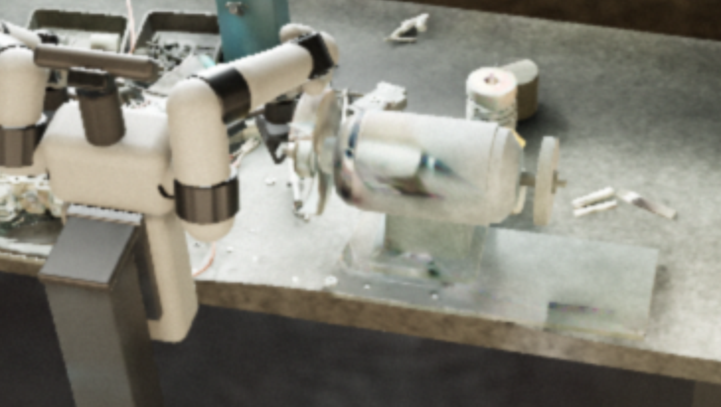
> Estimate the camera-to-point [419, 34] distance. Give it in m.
3.46
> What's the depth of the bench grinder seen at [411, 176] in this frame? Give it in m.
2.77
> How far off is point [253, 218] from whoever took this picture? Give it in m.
3.08
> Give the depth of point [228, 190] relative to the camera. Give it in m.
2.46
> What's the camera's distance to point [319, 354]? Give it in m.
3.62
